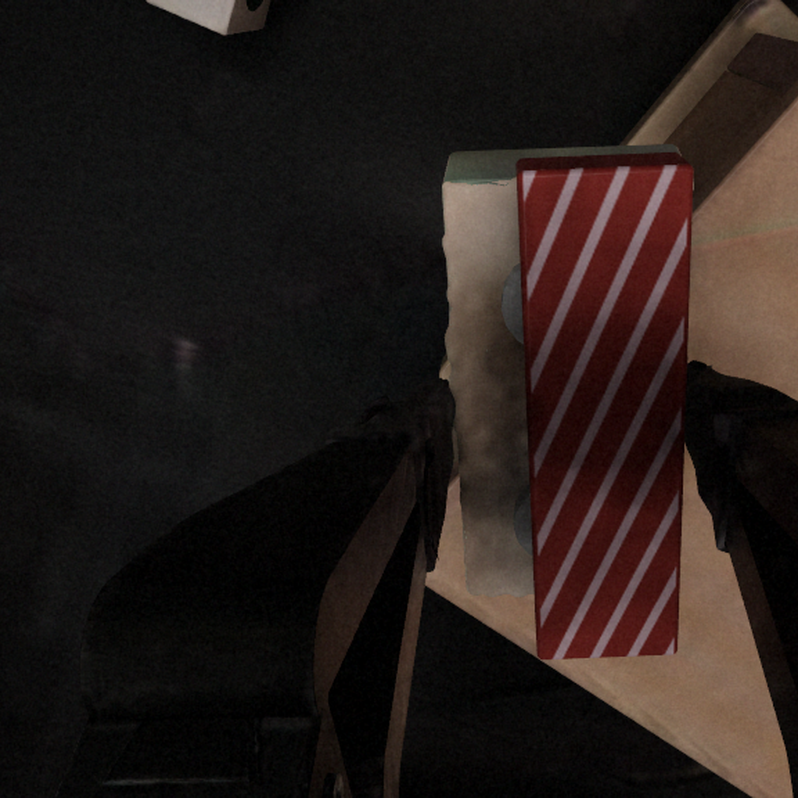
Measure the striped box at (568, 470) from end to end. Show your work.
True size ≈ 7.6 cm
Endpoints: (568, 148), (568, 659)
Size in pixels = 659 - 148 = 511 px
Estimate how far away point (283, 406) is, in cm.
30.5
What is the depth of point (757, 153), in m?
0.164
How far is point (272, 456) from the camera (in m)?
0.313
